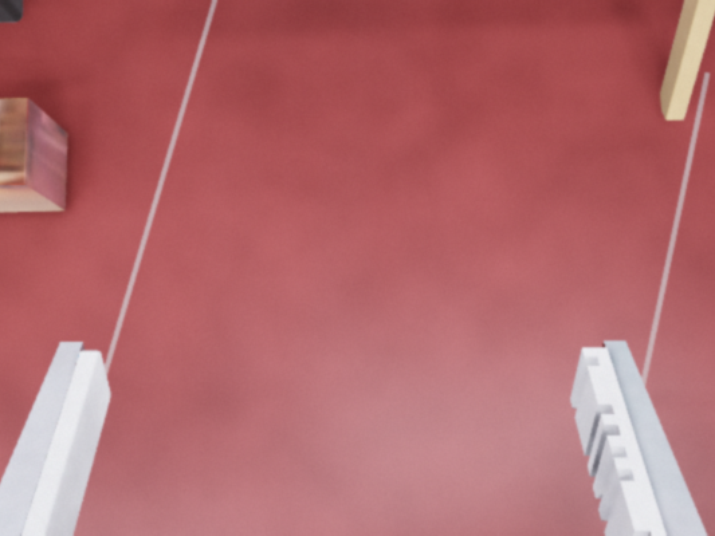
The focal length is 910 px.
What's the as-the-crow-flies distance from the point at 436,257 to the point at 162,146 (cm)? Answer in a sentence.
The distance from the point at 436,257 to the point at 162,146 is 35.3 cm.
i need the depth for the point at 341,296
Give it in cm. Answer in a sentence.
The point at 341,296 lies at roughly 105.4 cm from the camera.
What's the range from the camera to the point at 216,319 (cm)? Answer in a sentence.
The point at 216,319 appears at a camera distance of 105.2 cm.
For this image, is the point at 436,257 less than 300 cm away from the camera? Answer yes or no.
Yes.
